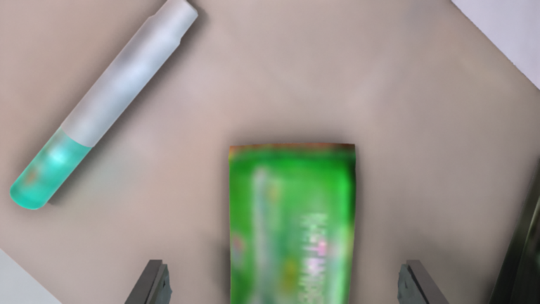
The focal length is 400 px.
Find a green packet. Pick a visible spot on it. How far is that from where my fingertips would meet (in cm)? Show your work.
Where the fingertips would meet: at (284, 280), depth ~ 14.2 cm
Green packet: at (276, 191), depth ~ 15.7 cm
Forward = object depth - fingertip depth = 15.7 - 14.2 = 1.5 cm
Right of the fingertips ~ -0.2 cm
Down from the fingertips ~ -3.0 cm
Total distance = sqrt(forward**2 + right**2 + down**2) = sqrt(1.5**2 + (-0.2)**2 + (-3.0)**2) = 3.4 cm
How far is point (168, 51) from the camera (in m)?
0.152
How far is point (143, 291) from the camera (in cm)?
12.5
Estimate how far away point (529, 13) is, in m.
0.158
